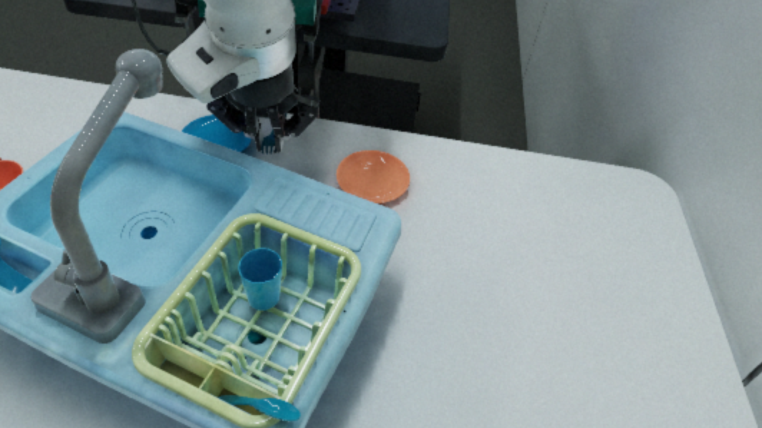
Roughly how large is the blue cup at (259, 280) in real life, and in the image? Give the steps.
Physical span: about 6.1 cm
Edge pixels: (259, 247), (259, 310)
Span in pixels = 310 - 247 = 63 px
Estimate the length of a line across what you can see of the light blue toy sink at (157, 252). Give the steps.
Physical span: about 27.1 cm
Edge pixels: (90, 377), (216, 144)
Span in pixels = sqrt((216 - 90)^2 + (377 - 144)^2) = 265 px
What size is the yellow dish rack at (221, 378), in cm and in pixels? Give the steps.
Physical span: about 18.0 cm
Edge pixels: (196, 403), (292, 226)
Span in pixels = sqrt((292 - 196)^2 + (403 - 226)^2) = 201 px
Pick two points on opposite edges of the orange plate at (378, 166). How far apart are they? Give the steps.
Physical span: about 9.8 cm
Edge pixels: (336, 176), (409, 176)
Span in pixels = 409 - 336 = 73 px
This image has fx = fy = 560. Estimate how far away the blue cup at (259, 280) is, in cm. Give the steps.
Distance from the camera = focal length * physical span / span in pixels = 560 * 6.1 / 63 = 54.2 cm
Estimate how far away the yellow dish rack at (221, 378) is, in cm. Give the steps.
Distance from the camera = focal length * physical span / span in pixels = 560 * 18.0 / 201 = 50.1 cm
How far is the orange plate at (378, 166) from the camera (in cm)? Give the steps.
Distance from the camera = focal length * physical span / span in pixels = 560 * 9.8 / 73 = 75.2 cm
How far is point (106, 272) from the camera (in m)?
0.442
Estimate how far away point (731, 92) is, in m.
0.690
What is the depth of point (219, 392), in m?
0.471
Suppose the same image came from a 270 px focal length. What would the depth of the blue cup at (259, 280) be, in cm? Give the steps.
Distance from the camera = focal length * physical span / span in pixels = 270 * 6.1 / 63 = 26.1 cm
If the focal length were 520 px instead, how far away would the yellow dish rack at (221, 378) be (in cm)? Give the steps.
Distance from the camera = focal length * physical span / span in pixels = 520 * 18.0 / 201 = 46.6 cm
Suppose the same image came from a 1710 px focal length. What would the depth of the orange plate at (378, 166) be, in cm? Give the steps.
Distance from the camera = focal length * physical span / span in pixels = 1710 * 9.8 / 73 = 229.6 cm
